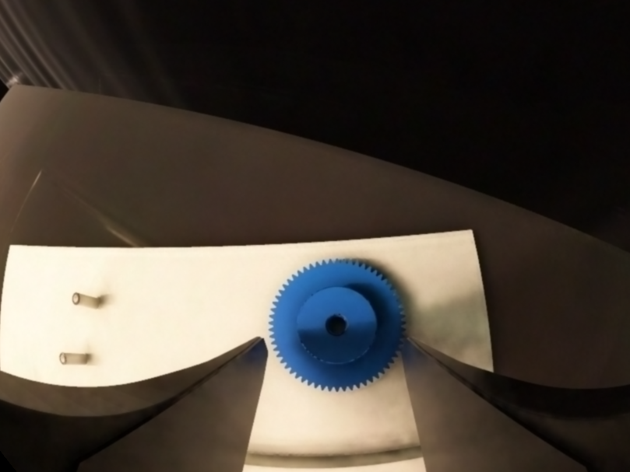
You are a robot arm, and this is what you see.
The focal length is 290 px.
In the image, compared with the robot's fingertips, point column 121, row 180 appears higher.
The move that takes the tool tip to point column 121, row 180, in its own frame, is 160mm to the left, 30mm up and 98mm forward.
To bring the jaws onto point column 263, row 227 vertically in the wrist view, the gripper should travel 10mm up.
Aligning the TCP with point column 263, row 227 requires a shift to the left.
